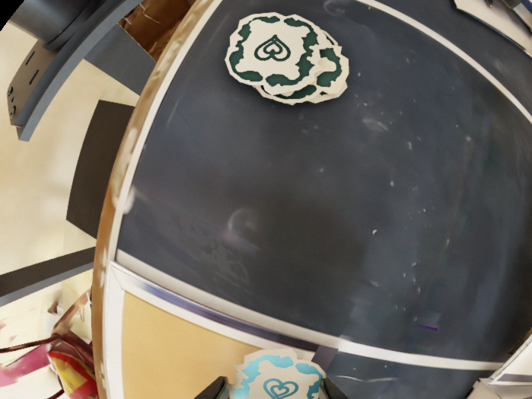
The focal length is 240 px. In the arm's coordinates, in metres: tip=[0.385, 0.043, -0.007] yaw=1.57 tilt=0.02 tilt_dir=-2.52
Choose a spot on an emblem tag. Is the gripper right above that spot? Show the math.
Emblem tag: at (291, 49)
Spot straight below the gripper: (276, 366)
Gap right in the picture ~ 0.008 m
Gap up in the picture ~ 0.182 m
Picture right, in the arm's axes = (cos(yaw), sin(yaw)) = (cos(1.57), sin(1.57)) = (0.001, 1.000)
Picture up, in the arm's axes = (-sin(yaw), cos(yaw)) = (-1.000, 0.001)
Move = gap right * picture right + gap up * picture up = 0.008 * (0.001, 1.000) + 0.182 * (-1.000, 0.001) = (-0.182, 0.008) m
Target = tip + move = (0.385, 0.043) + (-0.182, 0.008) = (0.203, 0.051) m
Distance to move = sqrt((-0.182)**2 + 0.008**2) = 0.182 m
Lined up (within 0.02 m)? 0.182 >= 0.02, so no
